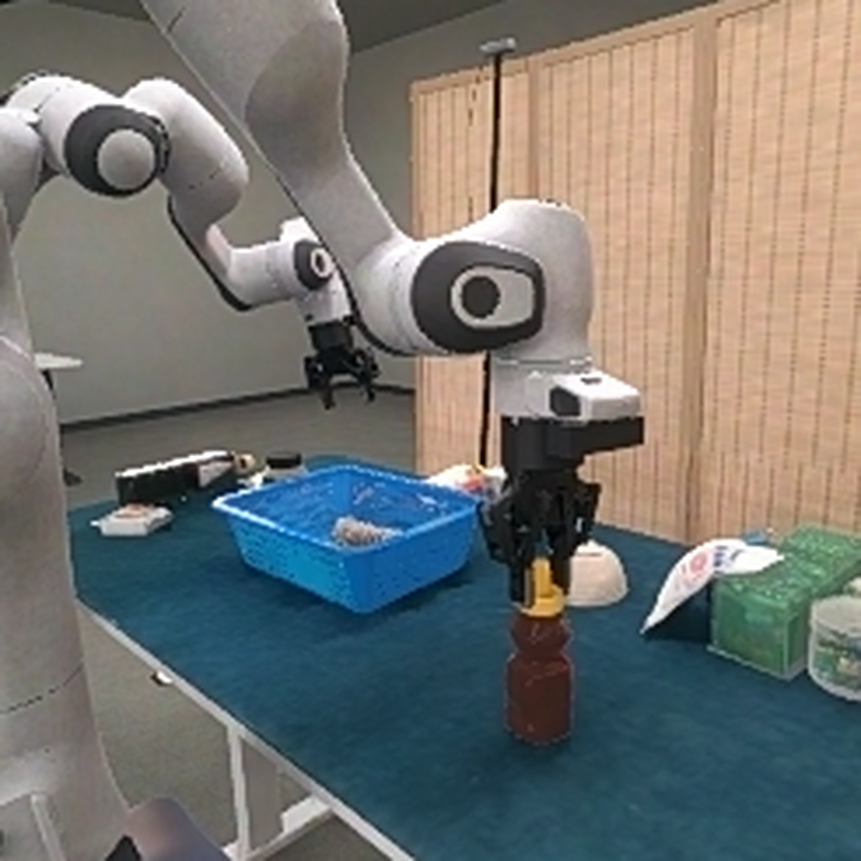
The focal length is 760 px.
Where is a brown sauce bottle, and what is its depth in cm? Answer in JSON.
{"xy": [530, 670], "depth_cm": 68.1}
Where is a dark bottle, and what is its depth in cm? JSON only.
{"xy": [155, 481], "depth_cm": 142.8}
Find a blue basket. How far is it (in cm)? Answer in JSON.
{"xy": [267, 551], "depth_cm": 107.1}
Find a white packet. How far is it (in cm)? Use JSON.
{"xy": [733, 554], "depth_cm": 86.1}
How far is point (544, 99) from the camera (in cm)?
197.6
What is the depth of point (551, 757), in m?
0.68
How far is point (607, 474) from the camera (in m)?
1.99
